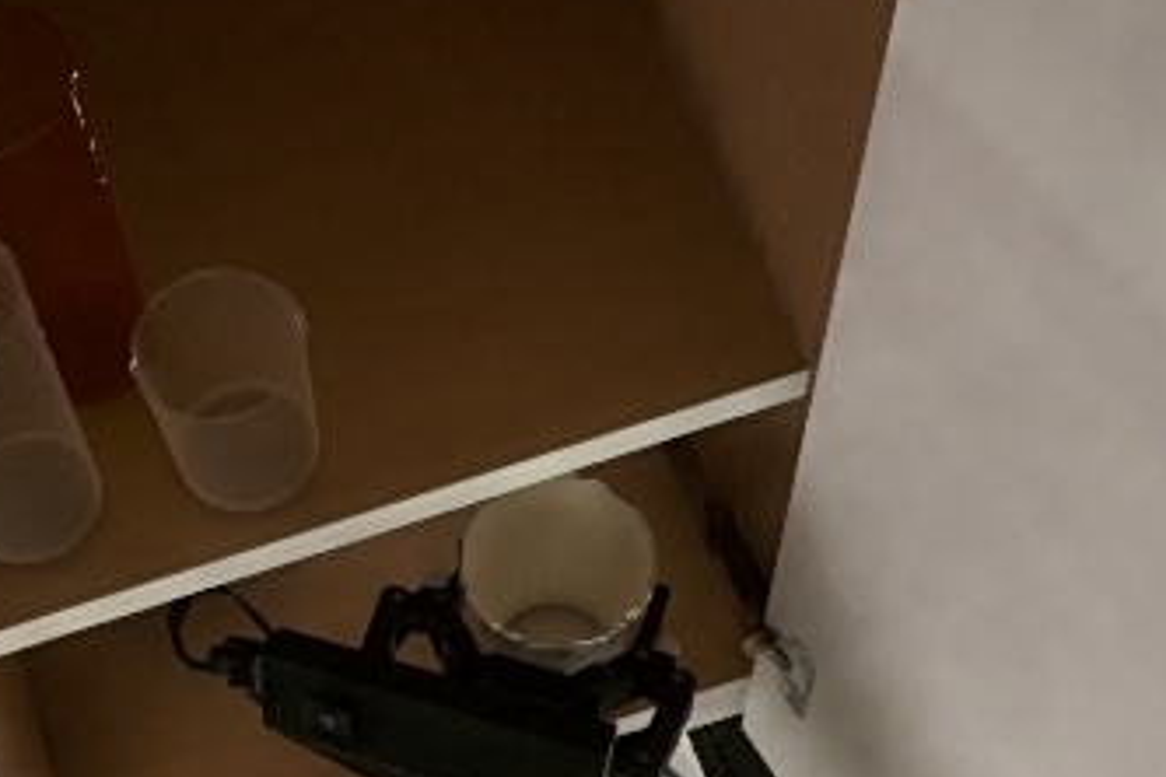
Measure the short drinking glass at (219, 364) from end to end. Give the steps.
Real span: about 8.9 cm
Edge pixels: (209, 269), (236, 510)
Span in pixels = sqrt((236 - 209)^2 + (510 - 269)^2) = 243 px
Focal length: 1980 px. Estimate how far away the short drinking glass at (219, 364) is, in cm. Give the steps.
Distance from the camera = focal length * real span / span in pixels = 1980 * 8.9 / 243 = 72.5 cm
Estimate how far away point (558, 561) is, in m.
0.956
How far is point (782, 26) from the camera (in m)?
0.656
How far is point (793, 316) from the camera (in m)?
0.744
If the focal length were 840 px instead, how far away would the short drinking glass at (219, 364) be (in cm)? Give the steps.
Distance from the camera = focal length * real span / span in pixels = 840 * 8.9 / 243 = 30.8 cm
